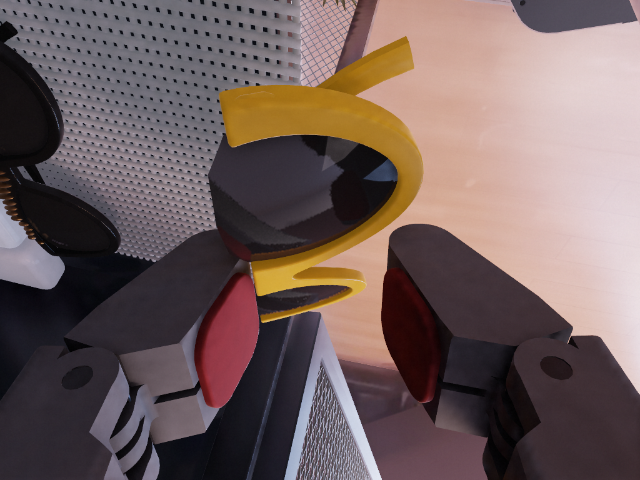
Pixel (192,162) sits 20.2 centimeters from the camera.
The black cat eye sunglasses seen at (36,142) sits 19.0 centimeters from the camera.
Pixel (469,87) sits 154.5 centimeters from the camera.
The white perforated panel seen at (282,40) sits 14.8 centimeters from the camera.
